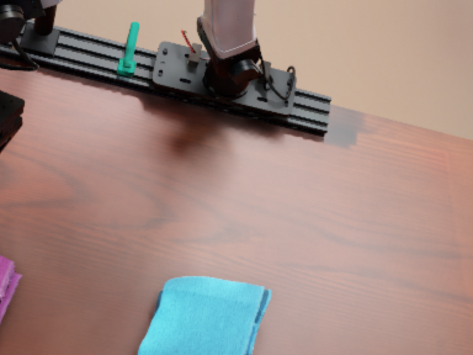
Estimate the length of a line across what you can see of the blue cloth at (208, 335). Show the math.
True span ≈ 12.7 cm
Endpoints: (150, 326), (254, 342)
Apparent span = √((254 − 150)² + (342 − 326)²) = 105 px
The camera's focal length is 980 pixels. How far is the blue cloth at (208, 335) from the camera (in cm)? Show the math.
Distance = focal length × true span ÷ apparent span = 980 × 12.7 ÷ 105 = 118.5 cm
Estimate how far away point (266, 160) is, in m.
1.393
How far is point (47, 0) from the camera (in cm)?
92.5
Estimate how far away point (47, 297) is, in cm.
120.3
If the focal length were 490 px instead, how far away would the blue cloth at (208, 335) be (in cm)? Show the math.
Distance = focal length × true span ÷ apparent span = 490 × 12.7 ÷ 105 = 59.3 cm
